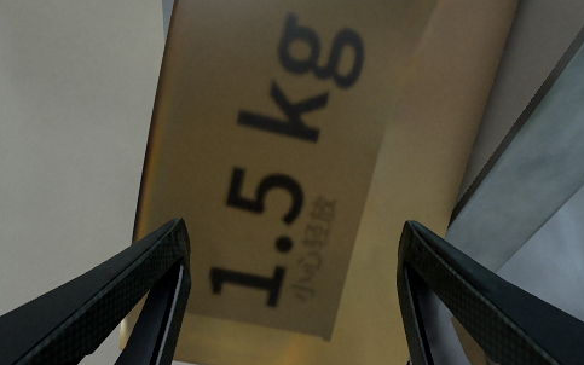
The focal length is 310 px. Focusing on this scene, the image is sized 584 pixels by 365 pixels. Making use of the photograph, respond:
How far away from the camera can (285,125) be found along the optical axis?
0.14m

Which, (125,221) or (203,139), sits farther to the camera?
(125,221)

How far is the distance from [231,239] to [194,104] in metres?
0.06

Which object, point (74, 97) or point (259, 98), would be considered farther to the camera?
point (74, 97)

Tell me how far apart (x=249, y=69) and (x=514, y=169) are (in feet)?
0.38

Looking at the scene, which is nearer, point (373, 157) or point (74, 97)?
point (373, 157)

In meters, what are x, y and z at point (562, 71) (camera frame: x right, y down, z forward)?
(0.087, -0.036, 0.102)

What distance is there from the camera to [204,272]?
0.471ft

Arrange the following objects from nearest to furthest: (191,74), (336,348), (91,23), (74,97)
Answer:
(191,74), (336,348), (91,23), (74,97)

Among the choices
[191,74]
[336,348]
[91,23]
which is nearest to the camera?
[191,74]

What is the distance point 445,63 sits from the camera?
138 millimetres

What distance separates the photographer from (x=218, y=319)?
0.15 metres

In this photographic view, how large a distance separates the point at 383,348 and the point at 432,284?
0.10 m

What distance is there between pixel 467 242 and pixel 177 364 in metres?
1.47

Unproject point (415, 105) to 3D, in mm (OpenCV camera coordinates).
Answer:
(55, -34, 140)

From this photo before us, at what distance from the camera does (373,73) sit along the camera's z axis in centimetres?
13.7

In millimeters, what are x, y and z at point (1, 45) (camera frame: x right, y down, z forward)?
(-514, -243, 549)

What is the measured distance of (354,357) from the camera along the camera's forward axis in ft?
0.50

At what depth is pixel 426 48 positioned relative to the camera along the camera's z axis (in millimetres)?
137

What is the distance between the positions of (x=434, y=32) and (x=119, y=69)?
0.56m

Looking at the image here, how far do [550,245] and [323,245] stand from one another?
61.5 centimetres

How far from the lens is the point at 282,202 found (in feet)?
0.47

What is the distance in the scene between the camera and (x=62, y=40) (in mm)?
528
